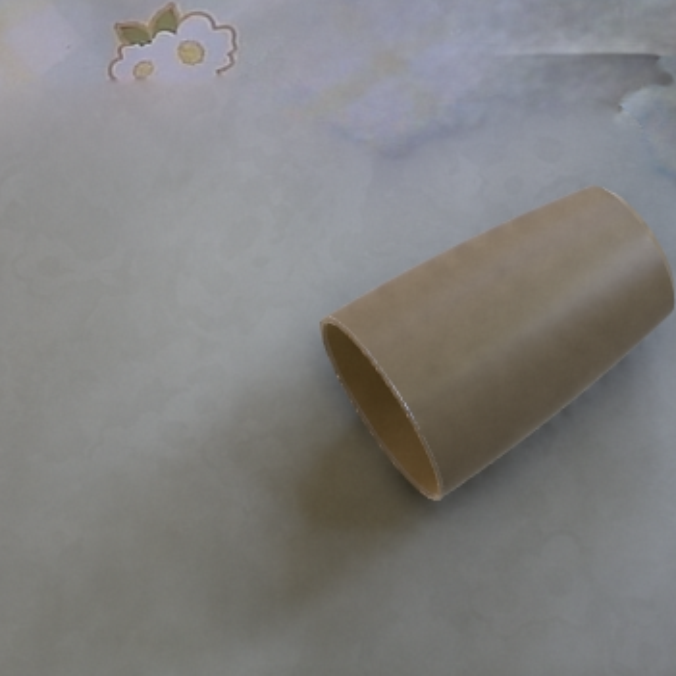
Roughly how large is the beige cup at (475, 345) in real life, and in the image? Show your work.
True span ~ 12.0 cm
Edges: (362, 421), (650, 229)
Span in the image = sqrt((650 - 362)**2 + (421 - 229)**2) = 346 px
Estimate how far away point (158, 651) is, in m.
0.621
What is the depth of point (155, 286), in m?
0.667
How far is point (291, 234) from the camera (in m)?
0.675
